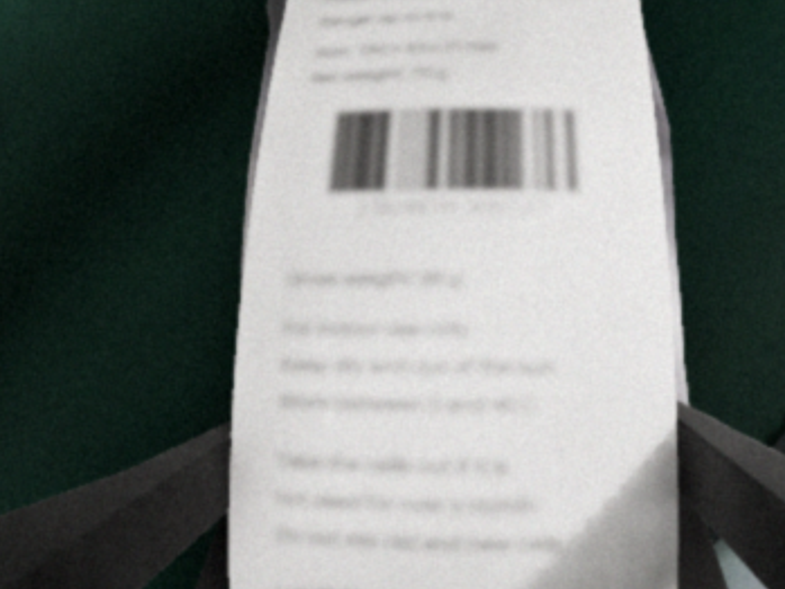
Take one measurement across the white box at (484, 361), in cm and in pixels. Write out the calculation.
Actual size ≈ 6.0 cm
Edge pixels: (236, 361), (674, 361)
Size in pixels = 674 - 236 = 438 px
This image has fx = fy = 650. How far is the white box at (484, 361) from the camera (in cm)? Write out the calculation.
Depth = focal length · actual size / size in pixels = 650 · 6.0 / 438 = 8.9 cm
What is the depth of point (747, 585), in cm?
11.5
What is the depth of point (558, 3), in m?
0.10
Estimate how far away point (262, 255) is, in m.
0.09
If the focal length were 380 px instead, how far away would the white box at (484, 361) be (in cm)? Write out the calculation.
Depth = focal length · actual size / size in pixels = 380 · 6.0 / 438 = 5.2 cm
